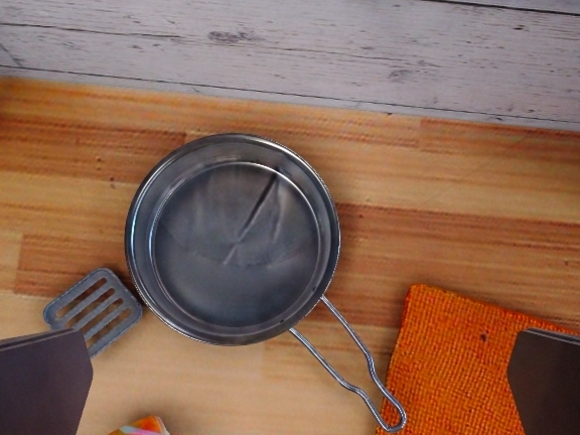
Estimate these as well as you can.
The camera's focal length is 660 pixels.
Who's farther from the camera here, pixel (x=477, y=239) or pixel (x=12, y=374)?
Pixel (x=477, y=239)
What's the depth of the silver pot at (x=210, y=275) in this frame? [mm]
~331 millimetres
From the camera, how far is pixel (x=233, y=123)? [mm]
~345 millimetres
